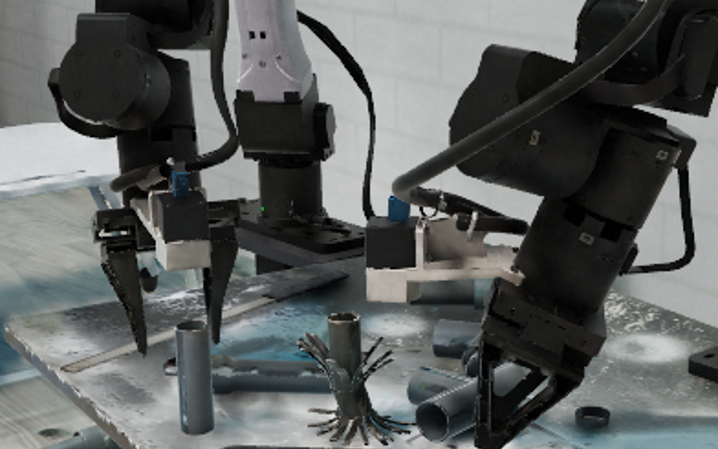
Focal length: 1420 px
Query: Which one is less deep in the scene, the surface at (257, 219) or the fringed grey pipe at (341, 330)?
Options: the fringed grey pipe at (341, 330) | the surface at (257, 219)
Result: the fringed grey pipe at (341, 330)
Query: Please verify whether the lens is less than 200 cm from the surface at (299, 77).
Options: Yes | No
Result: Yes
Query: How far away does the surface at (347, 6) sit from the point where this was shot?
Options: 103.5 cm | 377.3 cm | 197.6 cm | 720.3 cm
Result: 197.6 cm
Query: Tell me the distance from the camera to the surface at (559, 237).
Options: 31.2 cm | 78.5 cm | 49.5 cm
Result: 78.5 cm
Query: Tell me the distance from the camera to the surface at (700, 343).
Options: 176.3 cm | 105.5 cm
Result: 105.5 cm
